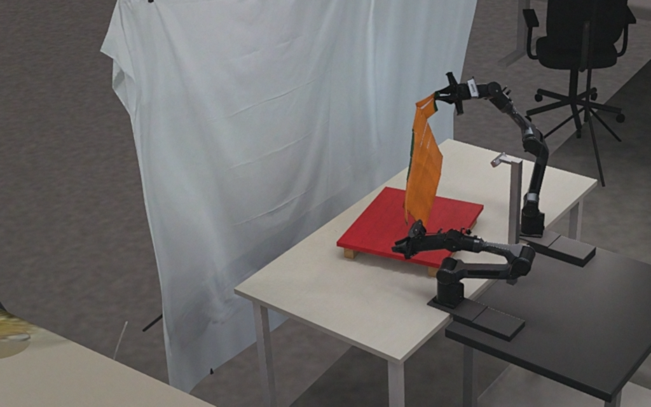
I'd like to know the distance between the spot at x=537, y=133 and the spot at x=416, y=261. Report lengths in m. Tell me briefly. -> Around 0.66 m.
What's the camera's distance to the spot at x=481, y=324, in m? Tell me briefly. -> About 3.64 m.
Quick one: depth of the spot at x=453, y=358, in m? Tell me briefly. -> About 4.67 m.
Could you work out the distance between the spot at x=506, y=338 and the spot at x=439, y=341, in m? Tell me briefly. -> Approximately 1.21 m.
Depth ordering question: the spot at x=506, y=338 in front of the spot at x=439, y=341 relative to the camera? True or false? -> True.
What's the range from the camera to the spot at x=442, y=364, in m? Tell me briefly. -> Maybe 4.64 m.
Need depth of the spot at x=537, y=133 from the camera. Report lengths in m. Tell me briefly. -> The spot at x=537, y=133 sits about 3.89 m away.
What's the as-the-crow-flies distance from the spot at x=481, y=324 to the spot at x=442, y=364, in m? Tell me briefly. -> Roughly 1.04 m.
